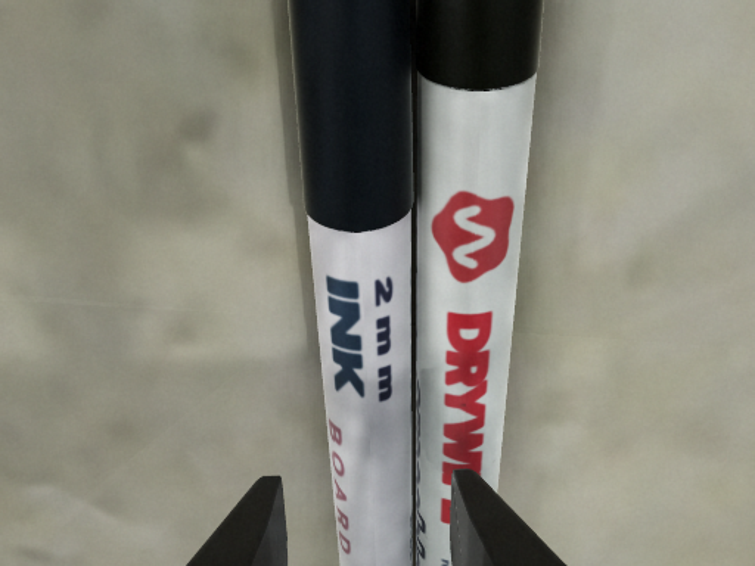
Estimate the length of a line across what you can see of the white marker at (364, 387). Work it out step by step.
Real span ≈ 1.4 cm
Endpoints: (323, 388), (411, 387)
Span in the image = √((411 - 323)² + (388 - 387)²) = 88 px
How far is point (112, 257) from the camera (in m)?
0.124
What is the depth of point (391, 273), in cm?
11.1
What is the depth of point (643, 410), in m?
0.148
